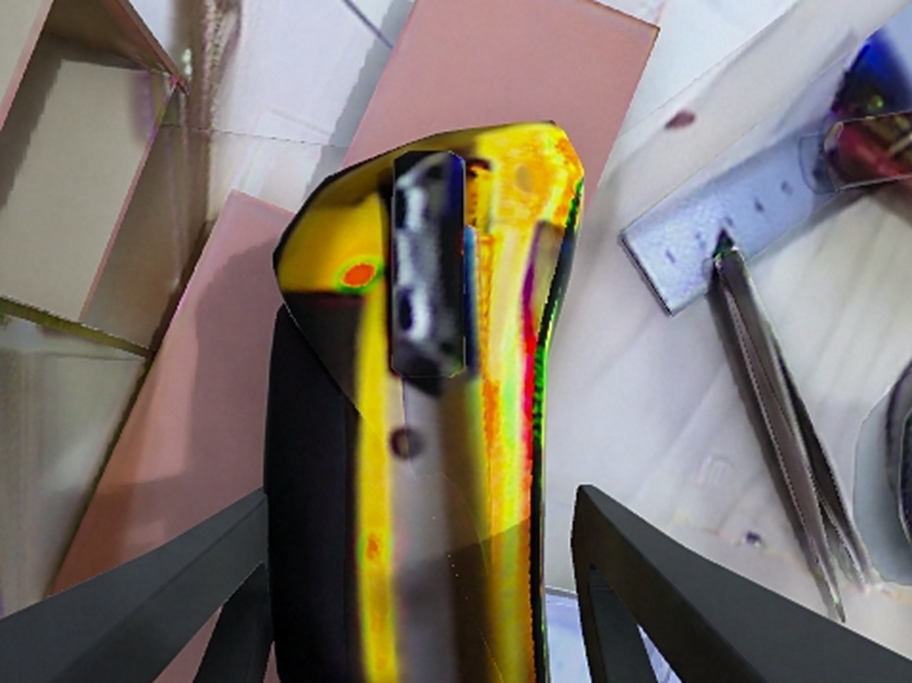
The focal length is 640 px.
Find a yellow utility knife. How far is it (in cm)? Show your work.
Location: (428, 470)
Endpoints: (263, 487), (545, 488)
Apparent span = √((545 − 263)² + (488 − 487)²) = 282 px
Actual span ≈ 4.7 cm
Depth = focal length × actual span ÷ apparent span = 640 × 4.7 ÷ 282 = 10.7 cm
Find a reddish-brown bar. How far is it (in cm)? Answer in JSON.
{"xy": [863, 159], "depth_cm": 18.3}
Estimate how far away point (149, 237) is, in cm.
19.8
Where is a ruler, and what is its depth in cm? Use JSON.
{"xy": [754, 174], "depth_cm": 19.4}
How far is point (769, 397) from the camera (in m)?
0.187
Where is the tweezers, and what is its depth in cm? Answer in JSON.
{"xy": [804, 474], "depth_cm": 18.7}
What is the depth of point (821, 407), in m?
0.193
